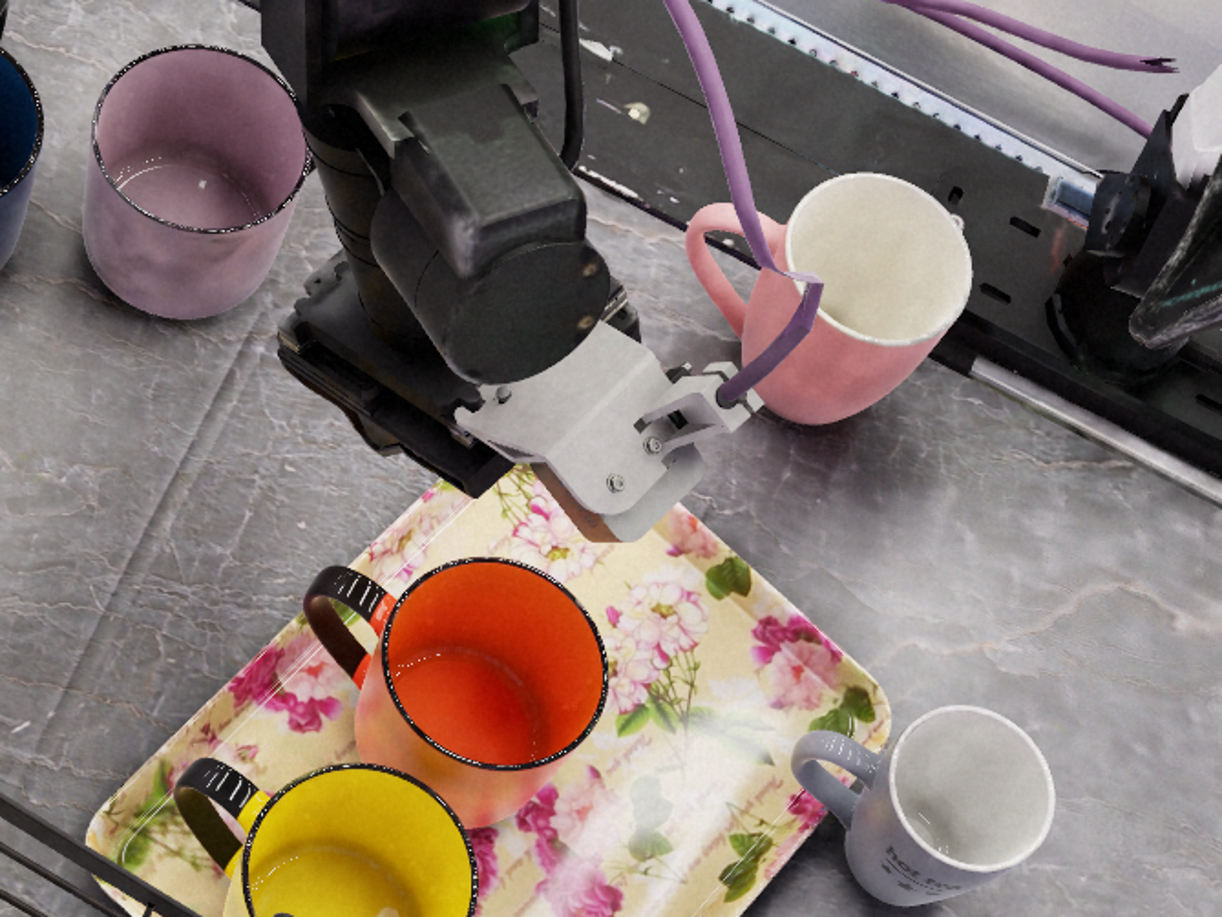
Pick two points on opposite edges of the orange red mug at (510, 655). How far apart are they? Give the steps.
Real span: about 10.4 cm
Edges: (354, 716), (595, 623)
Span in pixels = sqrt((595 - 354)^2 + (716 - 623)^2) = 258 px
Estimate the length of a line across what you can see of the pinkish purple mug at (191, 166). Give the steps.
Real span: about 11.6 cm
Edges: (130, 304), (242, 53)
Span in pixels = sqrt((242 - 130)^2 + (304 - 53)^2) = 275 px
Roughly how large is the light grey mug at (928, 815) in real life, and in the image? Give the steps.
Real span: about 7.6 cm
Edges: (911, 721), (944, 898)
Span in pixels = sqrt((944 - 911)^2 + (898 - 721)^2) = 180 px
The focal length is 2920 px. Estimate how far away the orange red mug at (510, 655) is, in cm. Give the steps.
Distance from the camera = focal length * real span / span in pixels = 2920 * 10.4 / 258 = 117.7 cm
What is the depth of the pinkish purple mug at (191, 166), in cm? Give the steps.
Distance from the camera = focal length * real span / span in pixels = 2920 * 11.6 / 275 = 123.2 cm
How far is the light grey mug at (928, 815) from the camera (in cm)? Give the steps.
Distance from the camera = focal length * real span / span in pixels = 2920 * 7.6 / 180 = 123.3 cm
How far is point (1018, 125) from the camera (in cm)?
138.7
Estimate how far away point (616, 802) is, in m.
1.204
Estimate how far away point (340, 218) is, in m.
0.946
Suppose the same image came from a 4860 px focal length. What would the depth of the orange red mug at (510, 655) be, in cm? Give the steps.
Distance from the camera = focal length * real span / span in pixels = 4860 * 10.4 / 258 = 195.9 cm
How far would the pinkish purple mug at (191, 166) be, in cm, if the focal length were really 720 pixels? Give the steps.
Distance from the camera = focal length * real span / span in pixels = 720 * 11.6 / 275 = 30.4 cm
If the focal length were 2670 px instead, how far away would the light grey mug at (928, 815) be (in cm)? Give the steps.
Distance from the camera = focal length * real span / span in pixels = 2670 * 7.6 / 180 = 112.7 cm
